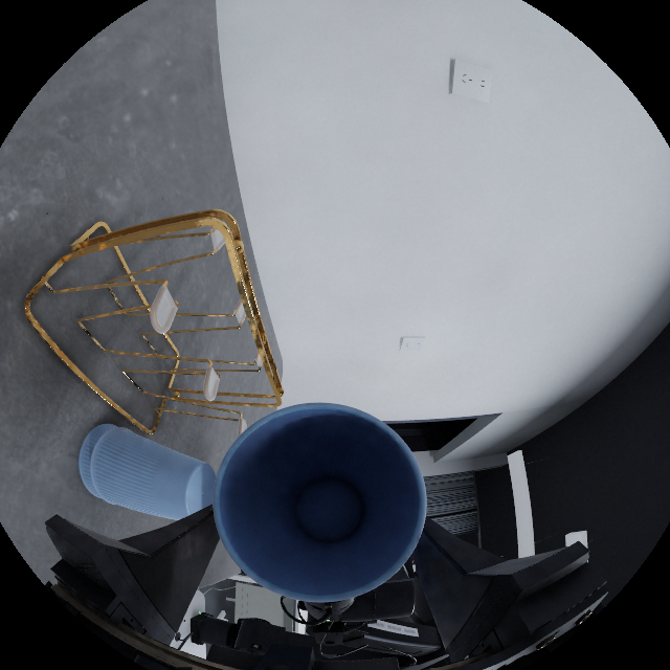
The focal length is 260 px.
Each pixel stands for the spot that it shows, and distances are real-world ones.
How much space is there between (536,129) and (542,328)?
2.688ft

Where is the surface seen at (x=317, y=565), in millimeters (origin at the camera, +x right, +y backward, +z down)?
(-9, -96, 115)

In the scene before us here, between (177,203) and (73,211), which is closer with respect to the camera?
(73,211)

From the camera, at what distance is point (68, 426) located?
5.53 inches

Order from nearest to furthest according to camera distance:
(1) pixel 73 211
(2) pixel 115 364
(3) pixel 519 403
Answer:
(1) pixel 73 211, (2) pixel 115 364, (3) pixel 519 403

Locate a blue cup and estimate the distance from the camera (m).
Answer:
[294,478], 0.159 m

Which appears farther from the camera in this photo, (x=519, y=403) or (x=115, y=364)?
(x=519, y=403)

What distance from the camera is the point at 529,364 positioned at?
3.655ft

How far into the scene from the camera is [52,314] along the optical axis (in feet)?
0.430

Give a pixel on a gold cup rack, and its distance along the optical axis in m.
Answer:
(264, 357), 0.228 m

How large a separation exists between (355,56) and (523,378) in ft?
5.229

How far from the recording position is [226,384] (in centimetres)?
52.1

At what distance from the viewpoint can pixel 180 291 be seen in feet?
1.139

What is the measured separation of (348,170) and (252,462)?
586 mm

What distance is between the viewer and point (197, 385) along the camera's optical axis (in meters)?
0.400

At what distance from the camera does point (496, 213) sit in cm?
55.0

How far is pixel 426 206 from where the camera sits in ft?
1.856

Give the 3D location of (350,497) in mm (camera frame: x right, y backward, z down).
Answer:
(11, -171, 121)

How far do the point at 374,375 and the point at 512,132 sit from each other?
3.466ft
